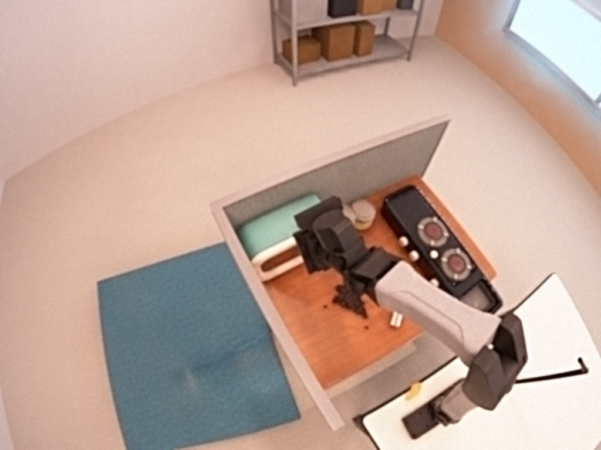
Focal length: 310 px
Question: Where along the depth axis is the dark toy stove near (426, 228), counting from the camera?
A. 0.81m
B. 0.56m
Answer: A

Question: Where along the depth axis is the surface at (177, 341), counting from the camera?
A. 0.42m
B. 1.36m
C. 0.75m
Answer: B

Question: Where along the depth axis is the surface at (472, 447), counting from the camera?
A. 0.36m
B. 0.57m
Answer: B

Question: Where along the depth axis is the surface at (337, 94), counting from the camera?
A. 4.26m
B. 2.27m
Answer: B

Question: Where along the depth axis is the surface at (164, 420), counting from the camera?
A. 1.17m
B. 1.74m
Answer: A

